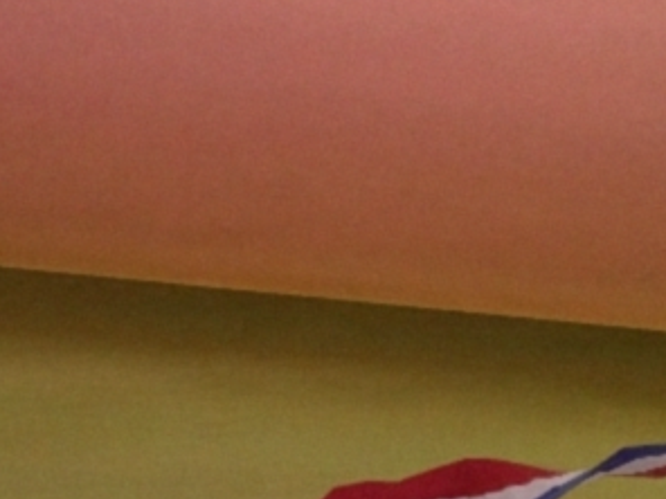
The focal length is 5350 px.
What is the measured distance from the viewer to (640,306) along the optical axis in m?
0.57

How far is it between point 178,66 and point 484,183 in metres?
0.03

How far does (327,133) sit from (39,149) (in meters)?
0.03

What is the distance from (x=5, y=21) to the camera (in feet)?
1.84

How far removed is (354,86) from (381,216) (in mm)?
15

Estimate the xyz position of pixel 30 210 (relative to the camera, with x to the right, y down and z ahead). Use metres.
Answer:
(-0.032, -0.004, 0.569)

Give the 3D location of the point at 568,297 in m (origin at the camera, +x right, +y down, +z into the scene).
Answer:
(0.025, 0.005, 0.567)

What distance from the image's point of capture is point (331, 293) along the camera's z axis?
0.58m

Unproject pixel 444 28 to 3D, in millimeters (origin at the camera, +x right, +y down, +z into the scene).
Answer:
(12, -23, 556)

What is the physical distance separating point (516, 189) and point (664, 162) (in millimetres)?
16

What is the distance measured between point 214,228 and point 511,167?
33mm

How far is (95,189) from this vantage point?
0.56 meters

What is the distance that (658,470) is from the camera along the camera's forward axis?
0.44 meters

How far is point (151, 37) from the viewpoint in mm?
559

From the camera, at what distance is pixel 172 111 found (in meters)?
0.56

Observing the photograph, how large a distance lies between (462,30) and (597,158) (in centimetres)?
1.9

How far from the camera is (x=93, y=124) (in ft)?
1.84

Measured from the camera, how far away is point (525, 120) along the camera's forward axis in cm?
55.5
